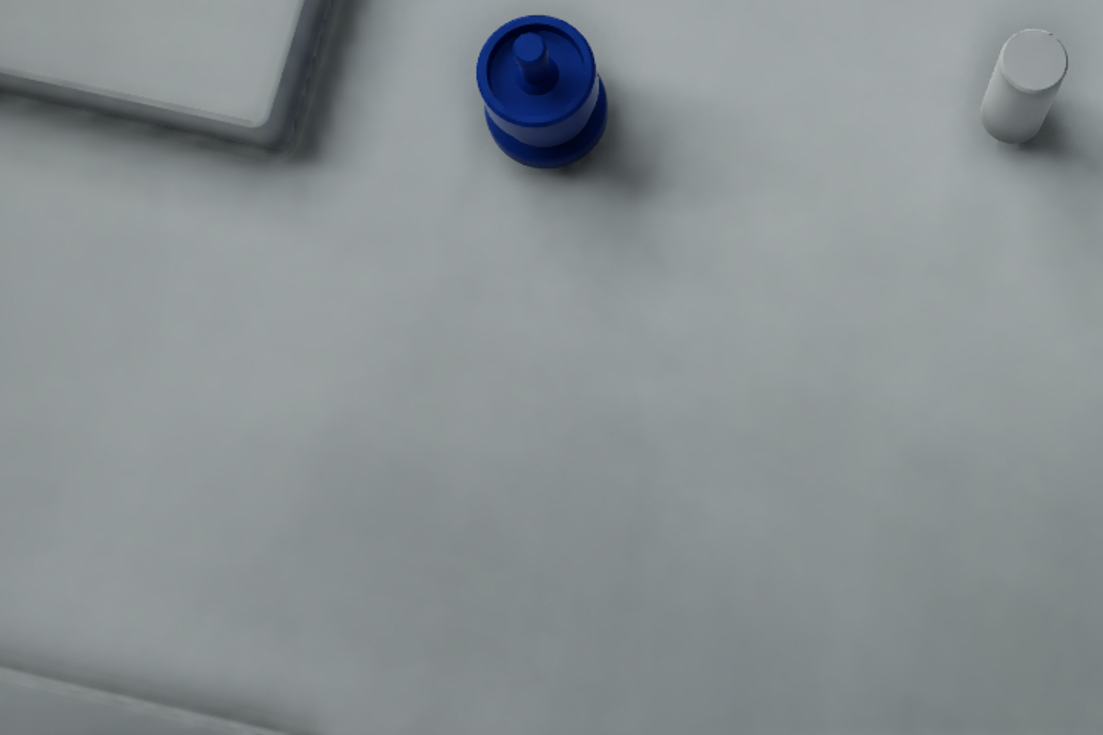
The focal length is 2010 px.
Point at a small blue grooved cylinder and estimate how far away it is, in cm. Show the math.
Pixel: (533, 121)
Edges: (484, 111), (598, 73)
Apparent span = sqrt((598 - 484)^2 + (111 - 73)^2) = 120 px
Real span: about 1.4 cm
Depth = focal length * real span / apparent span = 2010 * 1.4 / 120 = 23.4 cm
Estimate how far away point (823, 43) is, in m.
0.24
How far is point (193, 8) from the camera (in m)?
0.23
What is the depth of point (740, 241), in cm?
23.6
